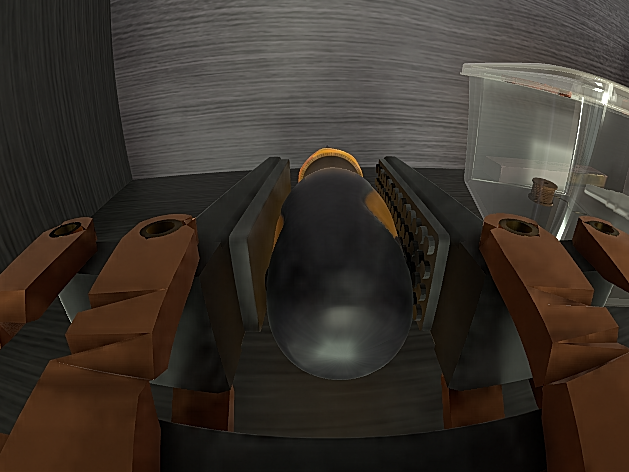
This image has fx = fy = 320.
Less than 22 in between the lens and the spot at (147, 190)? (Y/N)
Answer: Y
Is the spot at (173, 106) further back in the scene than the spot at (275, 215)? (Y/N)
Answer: Y
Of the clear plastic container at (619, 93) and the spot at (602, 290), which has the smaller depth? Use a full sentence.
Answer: Looking at the clear plastic container at (619, 93) and the spot at (602, 290), what sits nearer the lens is the spot at (602, 290).
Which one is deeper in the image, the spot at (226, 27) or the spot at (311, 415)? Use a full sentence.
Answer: Of the two, the spot at (311, 415) and the spot at (226, 27), the farther is the spot at (226, 27).
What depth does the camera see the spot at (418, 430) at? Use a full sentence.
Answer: The spot at (418, 430) is at a depth of 2.9 in.
